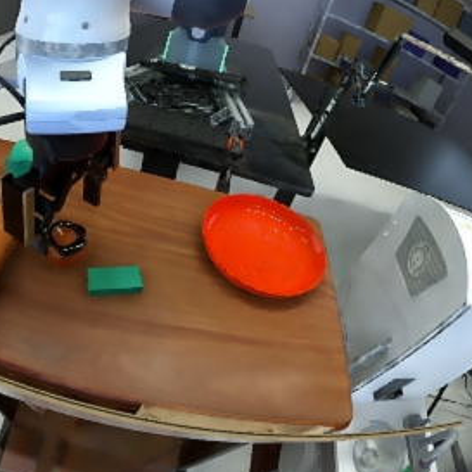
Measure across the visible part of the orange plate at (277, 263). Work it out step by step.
Real size ≈ 18.4 cm
Opposite edges: (207, 209), (317, 283)
Size in the image = √((317 − 207)² + (283 − 209)²) = 133 px
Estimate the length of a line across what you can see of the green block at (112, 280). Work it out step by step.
Real size ≈ 5.9 cm
Opposite edges: (88, 282), (141, 279)
Size in the image = √((141 − 88)² + (282 − 279)²) = 53 px
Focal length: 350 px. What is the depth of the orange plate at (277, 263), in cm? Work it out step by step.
Depth = focal length × real size ÷ size in the image = 350 × 18.4 ÷ 133 = 48.4 cm
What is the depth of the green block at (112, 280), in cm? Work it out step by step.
Depth = focal length × real size ÷ size in the image = 350 × 5.9 ÷ 53 = 39.0 cm
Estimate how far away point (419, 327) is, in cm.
44.6
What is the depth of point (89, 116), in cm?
19.4
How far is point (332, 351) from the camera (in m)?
0.376
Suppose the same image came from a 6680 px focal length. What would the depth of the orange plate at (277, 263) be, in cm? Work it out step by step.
Depth = focal length × real size ÷ size in the image = 6680 × 18.4 ÷ 133 = 924.2 cm
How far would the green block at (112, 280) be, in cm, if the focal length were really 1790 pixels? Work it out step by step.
Depth = focal length × real size ÷ size in the image = 1790 × 5.9 ÷ 53 = 199.3 cm
